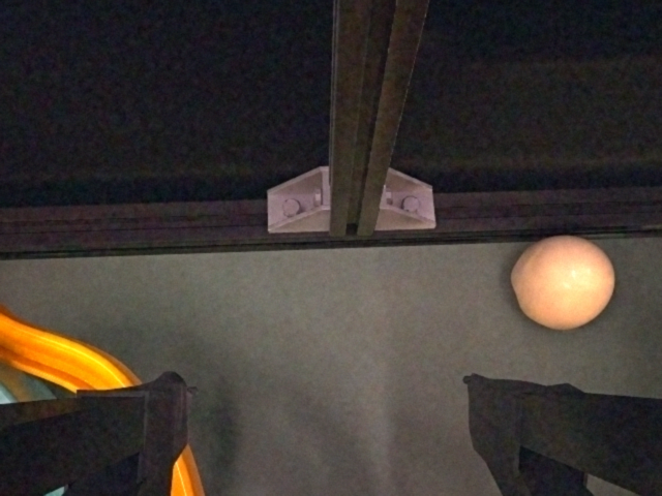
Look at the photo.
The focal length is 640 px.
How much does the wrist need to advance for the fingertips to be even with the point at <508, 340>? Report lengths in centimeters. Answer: 14.7 cm
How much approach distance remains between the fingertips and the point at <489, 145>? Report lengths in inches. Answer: 5.4 in
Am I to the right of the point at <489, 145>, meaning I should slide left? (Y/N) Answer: N
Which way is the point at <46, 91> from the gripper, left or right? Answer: left
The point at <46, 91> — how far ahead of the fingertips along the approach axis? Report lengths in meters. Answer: 0.086 m
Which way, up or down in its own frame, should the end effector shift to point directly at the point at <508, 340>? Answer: down
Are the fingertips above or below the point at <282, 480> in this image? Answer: above
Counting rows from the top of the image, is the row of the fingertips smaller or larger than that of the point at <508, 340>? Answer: larger
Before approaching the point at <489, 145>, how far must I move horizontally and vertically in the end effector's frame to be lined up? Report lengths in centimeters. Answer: 6.7 cm right and 4.8 cm up
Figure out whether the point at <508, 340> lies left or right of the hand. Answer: right
